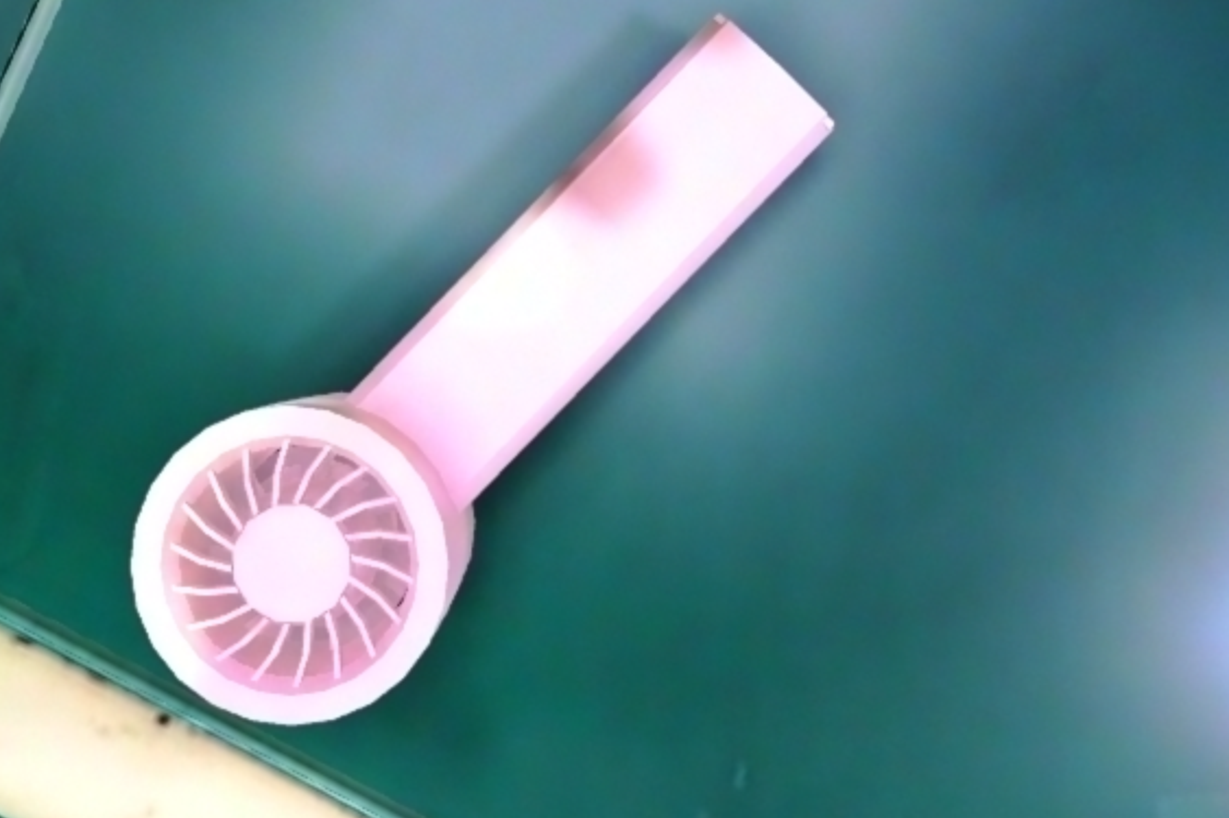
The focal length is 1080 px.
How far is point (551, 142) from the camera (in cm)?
24.5
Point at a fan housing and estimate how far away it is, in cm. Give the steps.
Position in the image: (404, 450)
Edge pixels: (192, 689), (721, 15)
Span in the image = √((721 − 192)² + (689 − 15)²) = 857 px
True span ≈ 16.8 cm
Depth = focal length × true span ÷ span in the image = 1080 × 16.8 ÷ 857 = 21.2 cm
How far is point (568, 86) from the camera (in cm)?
24.4
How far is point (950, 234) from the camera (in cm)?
24.0
